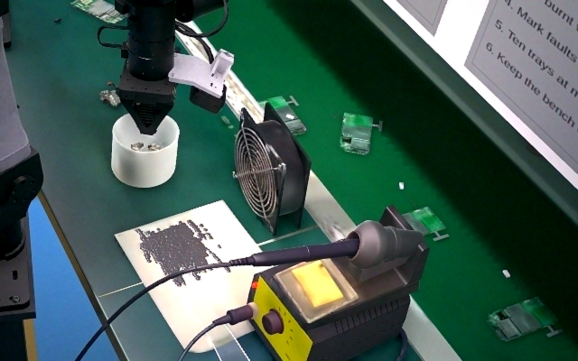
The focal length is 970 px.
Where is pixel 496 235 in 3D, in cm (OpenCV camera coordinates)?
(28.4, 7.5, 132.4)

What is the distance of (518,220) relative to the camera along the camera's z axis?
1350 mm

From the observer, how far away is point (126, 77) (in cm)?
117.5

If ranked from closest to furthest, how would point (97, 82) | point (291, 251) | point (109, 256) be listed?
point (291, 251) → point (109, 256) → point (97, 82)

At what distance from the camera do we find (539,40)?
832 millimetres

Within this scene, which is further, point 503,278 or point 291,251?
point 503,278

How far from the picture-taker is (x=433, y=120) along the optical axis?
1.493 m

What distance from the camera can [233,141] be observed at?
1371mm

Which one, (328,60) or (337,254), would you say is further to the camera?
(328,60)

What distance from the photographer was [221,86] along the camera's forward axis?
1.197 m

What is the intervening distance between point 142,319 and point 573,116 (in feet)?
1.830

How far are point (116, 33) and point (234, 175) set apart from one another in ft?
1.195

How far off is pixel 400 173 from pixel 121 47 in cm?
45.5

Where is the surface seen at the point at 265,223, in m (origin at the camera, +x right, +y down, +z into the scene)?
(-0.030, 0.056, 1.253)

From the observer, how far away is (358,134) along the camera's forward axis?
1.440 metres

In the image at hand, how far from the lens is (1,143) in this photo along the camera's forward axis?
1.036m

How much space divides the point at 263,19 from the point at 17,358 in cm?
69.9
